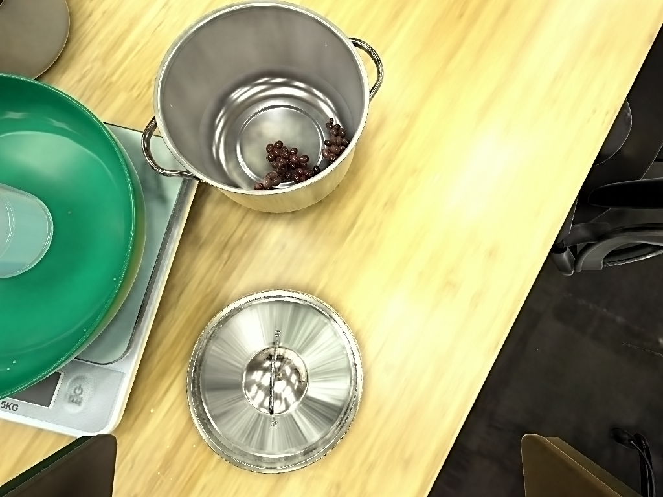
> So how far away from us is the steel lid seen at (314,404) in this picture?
Around 16.2 centimeters.
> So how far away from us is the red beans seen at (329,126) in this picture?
Around 17.9 centimeters.
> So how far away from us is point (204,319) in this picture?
Around 17.2 centimeters.
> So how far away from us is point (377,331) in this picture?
Around 17.4 centimeters.
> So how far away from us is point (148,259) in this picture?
Around 15.1 centimeters.
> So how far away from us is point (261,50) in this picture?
Around 16.7 centimeters.
